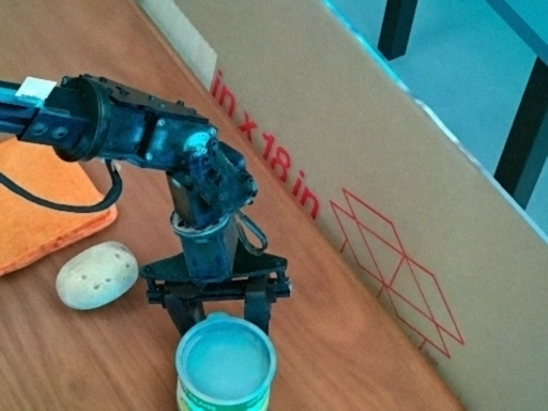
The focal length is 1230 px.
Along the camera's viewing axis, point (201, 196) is 760 mm out.
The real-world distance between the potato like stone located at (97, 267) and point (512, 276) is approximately 285 mm.
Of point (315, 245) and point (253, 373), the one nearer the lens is point (253, 373).
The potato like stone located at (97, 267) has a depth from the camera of 858 mm.
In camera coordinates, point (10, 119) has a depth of 662 mm.
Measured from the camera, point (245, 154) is 973 mm away.
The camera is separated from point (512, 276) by 779 mm.
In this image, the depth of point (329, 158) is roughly 907 mm.
